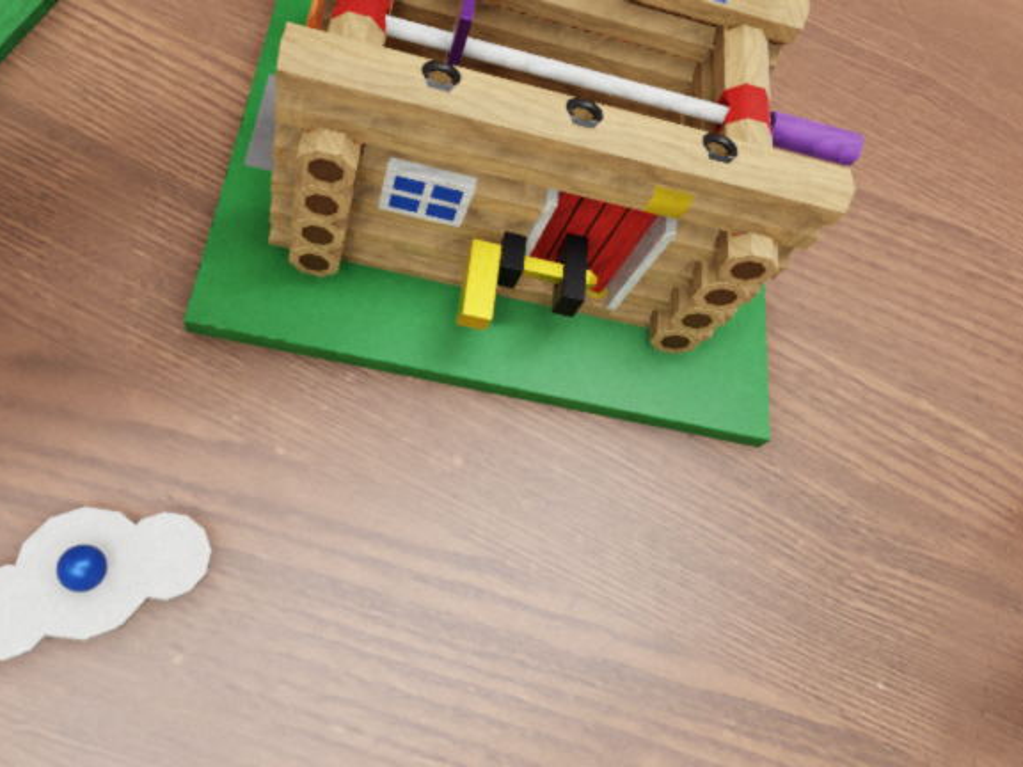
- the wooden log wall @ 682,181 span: 19.5 centimeters
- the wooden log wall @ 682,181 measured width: 3.2 centimeters
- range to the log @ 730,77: 34.8 centimeters
